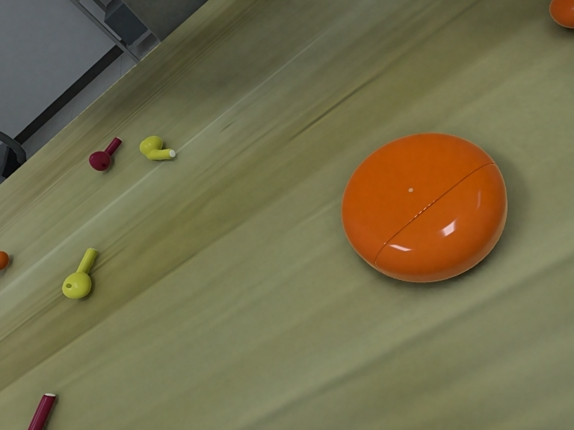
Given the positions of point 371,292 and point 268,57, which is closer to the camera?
point 371,292

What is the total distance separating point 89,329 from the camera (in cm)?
18.9

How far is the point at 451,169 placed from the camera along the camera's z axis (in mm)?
97

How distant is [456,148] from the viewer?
100 mm

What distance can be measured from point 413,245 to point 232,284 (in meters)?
0.086

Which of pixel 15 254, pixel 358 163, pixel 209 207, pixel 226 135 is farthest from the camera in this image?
pixel 15 254

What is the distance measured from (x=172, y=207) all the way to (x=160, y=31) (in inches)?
10.14

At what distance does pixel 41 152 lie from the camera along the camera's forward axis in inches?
15.07

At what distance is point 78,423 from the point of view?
16.0cm

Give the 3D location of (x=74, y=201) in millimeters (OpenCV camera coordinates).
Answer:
(-174, -11, 277)

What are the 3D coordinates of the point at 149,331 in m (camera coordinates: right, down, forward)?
(-0.066, 0.057, 0.164)

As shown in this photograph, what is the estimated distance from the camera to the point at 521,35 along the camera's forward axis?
134mm

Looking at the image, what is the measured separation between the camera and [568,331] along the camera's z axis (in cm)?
8.7

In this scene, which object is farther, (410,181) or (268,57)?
(268,57)

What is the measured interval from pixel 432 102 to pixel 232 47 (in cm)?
17.7

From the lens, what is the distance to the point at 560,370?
8.4 centimetres

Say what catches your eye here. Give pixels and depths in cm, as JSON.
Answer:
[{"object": "magenta earbud", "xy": [44, 403], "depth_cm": 17.0}, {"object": "yellow earbud", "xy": [155, 145], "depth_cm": 23.2}, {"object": "orange charging case", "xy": [392, 225], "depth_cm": 9.9}]

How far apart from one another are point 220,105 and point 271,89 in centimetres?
4.2
